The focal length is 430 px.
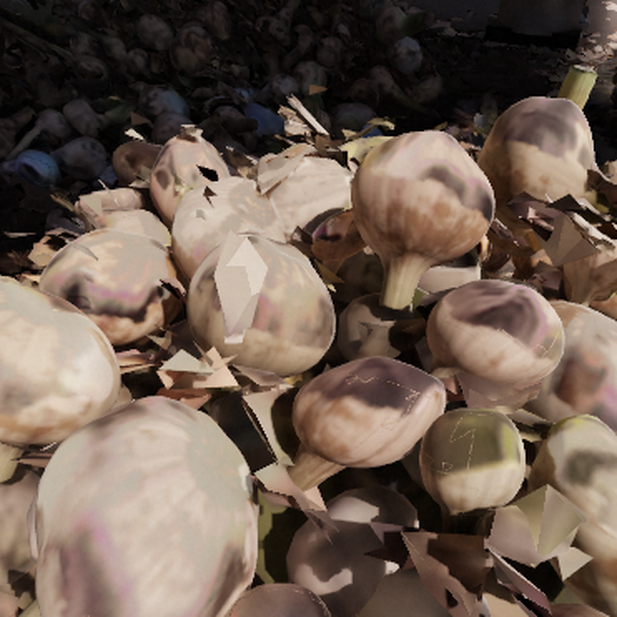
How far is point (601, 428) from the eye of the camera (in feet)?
0.341

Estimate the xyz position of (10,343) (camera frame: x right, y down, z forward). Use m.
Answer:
(-0.082, 0.013, 0.131)

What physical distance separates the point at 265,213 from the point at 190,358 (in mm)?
125

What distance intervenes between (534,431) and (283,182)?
0.161m

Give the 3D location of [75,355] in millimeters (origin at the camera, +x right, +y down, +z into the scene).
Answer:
(-69, 17, 140)

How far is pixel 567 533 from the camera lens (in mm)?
78

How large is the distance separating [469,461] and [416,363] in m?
0.061

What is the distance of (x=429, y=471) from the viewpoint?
0.318ft

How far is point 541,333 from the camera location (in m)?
0.121

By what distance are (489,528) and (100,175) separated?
57.7cm

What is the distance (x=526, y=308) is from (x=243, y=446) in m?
0.105

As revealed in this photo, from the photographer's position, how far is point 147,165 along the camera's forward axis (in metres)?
0.346

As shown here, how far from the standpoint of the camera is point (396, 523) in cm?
11.6

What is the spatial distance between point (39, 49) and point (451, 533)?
2.273ft

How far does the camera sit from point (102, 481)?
0.308 feet

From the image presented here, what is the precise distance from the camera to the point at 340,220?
0.212m

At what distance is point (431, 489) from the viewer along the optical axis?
96 mm

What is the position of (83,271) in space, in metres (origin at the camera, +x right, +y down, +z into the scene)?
(-0.087, -0.010, 0.187)
